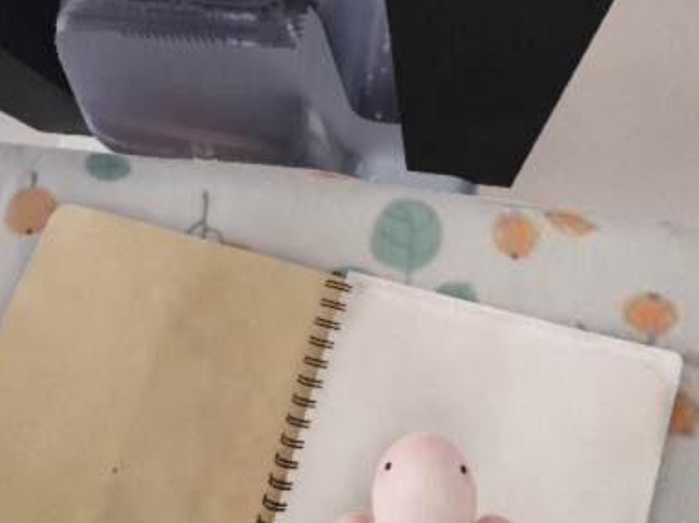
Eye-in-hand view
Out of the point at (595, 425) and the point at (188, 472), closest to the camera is the point at (595, 425).
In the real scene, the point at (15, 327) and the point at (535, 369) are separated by 228 mm, point to point.
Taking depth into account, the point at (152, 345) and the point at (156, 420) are 32 mm apart.
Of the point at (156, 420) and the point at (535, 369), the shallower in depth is the point at (535, 369).
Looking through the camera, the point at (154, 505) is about 180 mm away.
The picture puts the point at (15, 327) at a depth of 206 mm.
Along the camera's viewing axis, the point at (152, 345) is 190 mm out.
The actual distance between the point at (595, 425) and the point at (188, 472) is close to 172 mm.
